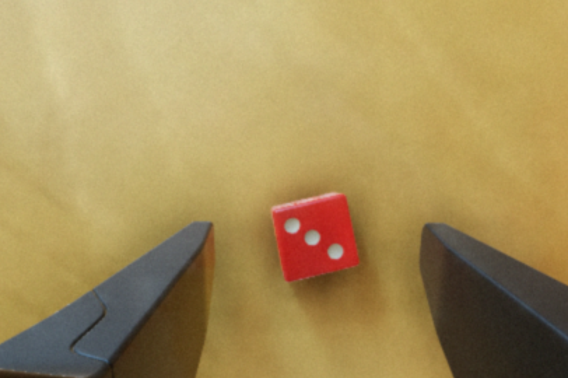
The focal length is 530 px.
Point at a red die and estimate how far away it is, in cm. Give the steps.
Pixel: (300, 226)
Edge pixels: (306, 199), (323, 274)
Size in pixels = sqrt((323 - 306)**2 + (274 - 199)**2) = 77 px
Real size ~ 1.5 cm
Distance = focal length * real size / size in pixels = 530 * 1.5 / 77 = 10.3 cm
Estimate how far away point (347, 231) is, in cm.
10.6
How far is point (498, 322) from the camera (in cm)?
7.6
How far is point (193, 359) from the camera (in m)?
0.088
